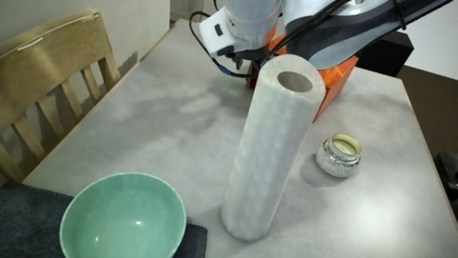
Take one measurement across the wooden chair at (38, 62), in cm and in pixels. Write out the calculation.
Real size ≈ 17.3 cm
Endpoints: (12, 37), (78, 101)
Apparent size = √((78 − 12)² + (101 − 37)²) = 92 px
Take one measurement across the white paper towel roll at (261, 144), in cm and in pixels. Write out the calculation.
Real size ≈ 7.2 cm
Endpoints: (242, 136), (296, 159)
Apparent size = √((296 − 242)² + (159 − 136)²) = 59 px
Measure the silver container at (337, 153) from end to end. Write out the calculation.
Real size ≈ 9.1 cm
Endpoints: (327, 174), (351, 137)
Apparent size = √((351 − 327)² + (174 − 137)²) = 44 px
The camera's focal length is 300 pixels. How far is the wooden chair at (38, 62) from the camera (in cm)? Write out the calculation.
Depth = focal length × real size / apparent size = 300 × 17.3 / 92 = 56.4 cm
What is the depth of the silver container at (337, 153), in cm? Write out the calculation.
Depth = focal length × real size / apparent size = 300 × 9.1 / 44 = 62.0 cm
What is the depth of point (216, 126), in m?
0.650
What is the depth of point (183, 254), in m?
0.434
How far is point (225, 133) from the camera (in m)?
0.639
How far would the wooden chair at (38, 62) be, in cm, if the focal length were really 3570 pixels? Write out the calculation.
Depth = focal length × real size / apparent size = 3570 × 17.3 / 92 = 671.3 cm
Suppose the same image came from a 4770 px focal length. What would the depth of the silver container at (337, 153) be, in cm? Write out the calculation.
Depth = focal length × real size / apparent size = 4770 × 9.1 / 44 = 986.5 cm
